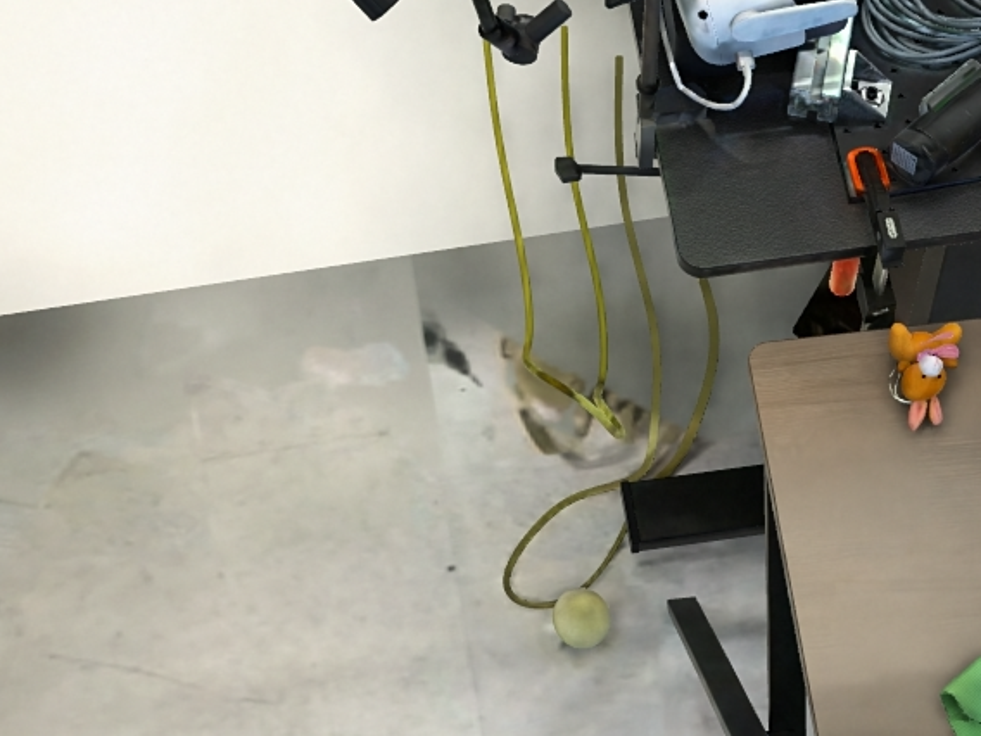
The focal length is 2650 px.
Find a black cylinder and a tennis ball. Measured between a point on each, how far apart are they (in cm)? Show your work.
Black cylinder: pixel (931, 147), depth ≈ 208.1 cm
Tennis ball: pixel (586, 621), depth ≈ 269.3 cm
Offset in the image plane ≈ 52.7 cm
Depth offset = 269.3 - 208.1 = 61.2 cm
Straight-line distance = √(offset in the image plane² + depth offset²) = √(52.7² + 61.2²) = 80.8 cm
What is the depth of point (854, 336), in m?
2.109
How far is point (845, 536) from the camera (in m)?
2.022
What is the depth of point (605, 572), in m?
2.780
